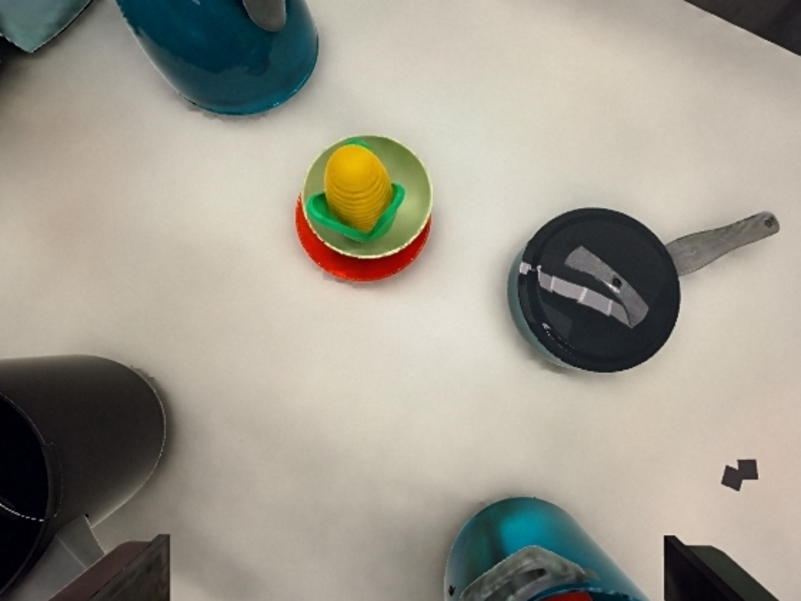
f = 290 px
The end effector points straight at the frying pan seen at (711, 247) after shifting 8.0 inches right and 3.4 inches up.
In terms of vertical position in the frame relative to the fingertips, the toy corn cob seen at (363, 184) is further up.
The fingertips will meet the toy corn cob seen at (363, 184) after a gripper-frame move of 1.3 inches left, 4.2 inches up and 3.3 inches forward.
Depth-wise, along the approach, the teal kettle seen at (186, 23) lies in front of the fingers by 4.5 inches.
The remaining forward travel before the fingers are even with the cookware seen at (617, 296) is 4.7 inches.
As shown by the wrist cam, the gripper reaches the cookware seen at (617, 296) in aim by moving up.
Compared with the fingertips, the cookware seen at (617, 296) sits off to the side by 4.6 inches right.
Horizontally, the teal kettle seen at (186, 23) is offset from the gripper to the left.
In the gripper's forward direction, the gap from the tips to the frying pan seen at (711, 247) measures 5.7 inches.
